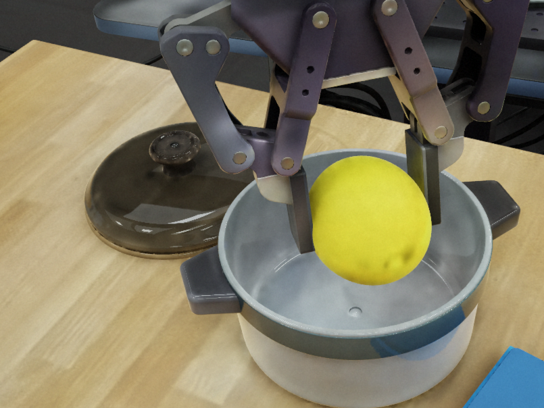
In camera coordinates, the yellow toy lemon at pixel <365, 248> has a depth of 11.7 inches.
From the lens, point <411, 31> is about 10.9 inches away.
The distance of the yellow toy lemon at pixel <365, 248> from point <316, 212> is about 1.1 inches.
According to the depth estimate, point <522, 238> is 16.6 inches from the camera.
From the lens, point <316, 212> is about 12.3 inches away.
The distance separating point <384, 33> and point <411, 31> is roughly 0.4 inches.
